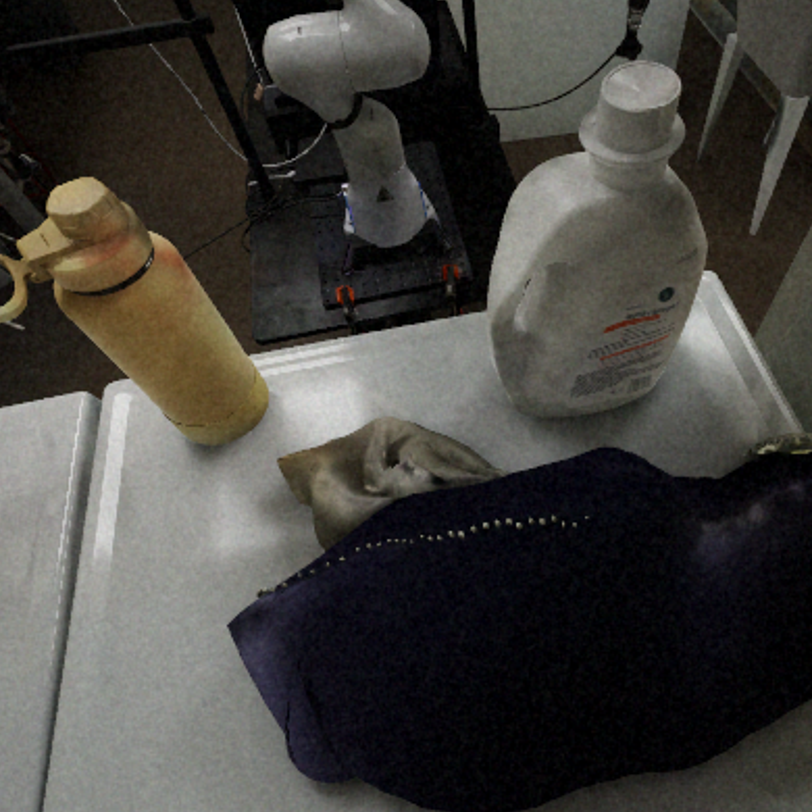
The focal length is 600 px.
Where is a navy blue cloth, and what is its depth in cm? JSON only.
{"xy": [504, 658], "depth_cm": 34.6}
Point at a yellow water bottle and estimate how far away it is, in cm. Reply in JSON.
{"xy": [221, 402], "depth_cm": 54.6}
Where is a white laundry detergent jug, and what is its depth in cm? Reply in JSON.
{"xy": [619, 307], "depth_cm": 46.6}
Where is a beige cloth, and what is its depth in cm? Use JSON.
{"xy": [402, 454], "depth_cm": 55.0}
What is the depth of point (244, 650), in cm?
42.0
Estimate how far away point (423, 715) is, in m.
0.360
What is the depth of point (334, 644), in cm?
40.1
